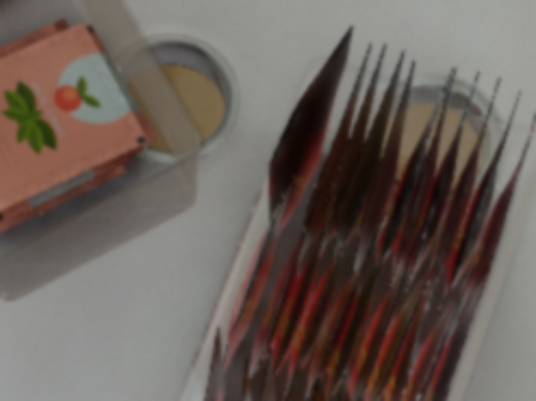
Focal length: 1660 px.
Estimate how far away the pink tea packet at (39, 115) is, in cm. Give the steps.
Physical size ≈ 6.5 cm
Opposite edges: (10, 54), (69, 179)
Size in pixels = √((69 − 10)² + (179 − 54)²) = 138 px
Distance = focal length × physical size / size in pixels = 1660 × 6.5 / 138 = 78.2 cm
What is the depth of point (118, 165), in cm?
74.7
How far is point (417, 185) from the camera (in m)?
0.710
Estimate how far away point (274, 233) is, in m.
0.695
